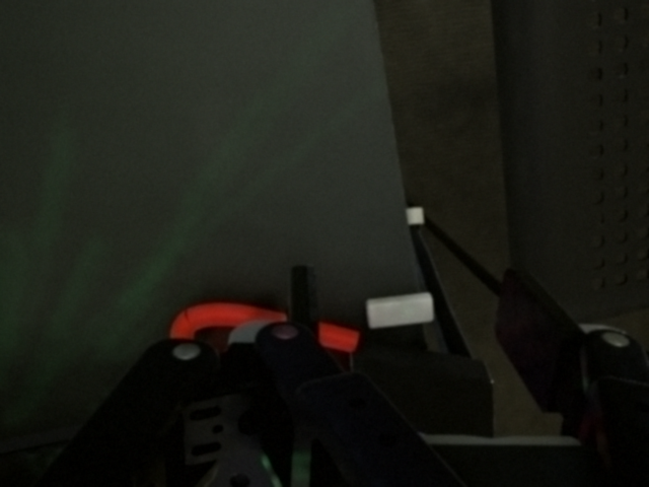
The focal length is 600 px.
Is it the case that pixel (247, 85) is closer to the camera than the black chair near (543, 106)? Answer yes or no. yes
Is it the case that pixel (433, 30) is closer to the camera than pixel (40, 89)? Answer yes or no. no
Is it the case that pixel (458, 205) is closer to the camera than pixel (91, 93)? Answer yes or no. no
